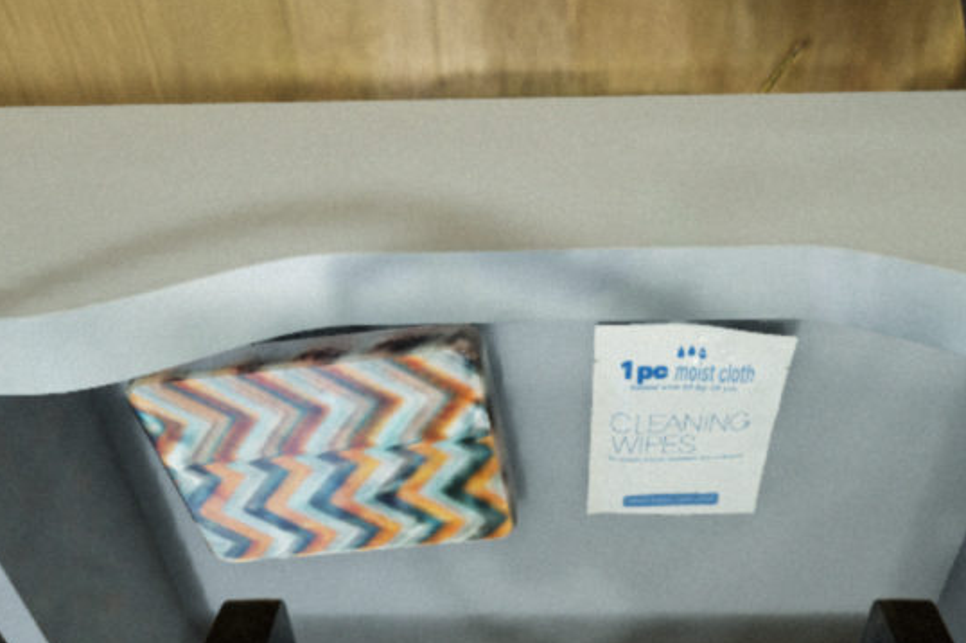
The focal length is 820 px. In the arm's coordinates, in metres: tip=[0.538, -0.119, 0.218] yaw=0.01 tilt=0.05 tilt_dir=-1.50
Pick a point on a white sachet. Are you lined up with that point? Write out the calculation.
White sachet: pixel (677, 394)
Spot straight below the gripper: (562, 186)
Error right in the picture ≈ 0.036 m
Error up in the picture ≈ -0.067 m
Picture right, in the arm's axes = (cos(yaw), sin(yaw)) = (cos(0.01), sin(0.01)) = (1.000, 0.010)
Picture up, in the arm's axes = (-sin(yaw), cos(yaw)) = (-0.010, 1.000)
Move = error right * picture right + error up * picture up = 0.036 * (1.000, 0.010) + (-0.067) * (-0.010, 1.000) = (0.037, -0.067) m
New position = tip + move = (0.538, -0.119) + (0.037, -0.067) = (0.575, -0.186) m
Length of the move = sqrt(0.037^2 + (-0.067)^2) = 0.077 m
Lined up (within 0.02 m)? 0.077 >= 0.02, so no
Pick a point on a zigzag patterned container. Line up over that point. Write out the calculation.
Zigzag patterned container: pixel (379, 424)
Spot straight below the gripper: (562, 186)
Error right in the picture ≈ -0.055 m
Error up in the picture ≈ -0.069 m
Picture right, in the arm's axes = (cos(yaw), sin(yaw)) = (cos(0.01), sin(0.01)) = (1.000, 0.010)
Picture up, in the arm's axes = (-sin(yaw), cos(yaw)) = (-0.010, 1.000)
Move = error right * picture right + error up * picture up = -0.055 * (1.000, 0.010) + (-0.069) * (-0.010, 1.000) = (-0.054, -0.070) m
New position = tip + move = (0.538, -0.119) + (-0.054, -0.070) = (0.484, -0.189) m
Length of the move = sqrt((-0.054)^2 + (-0.070)^2) = 0.088 m
Already lined up (within 0.02 m)? 0.088 >= 0.02, so no
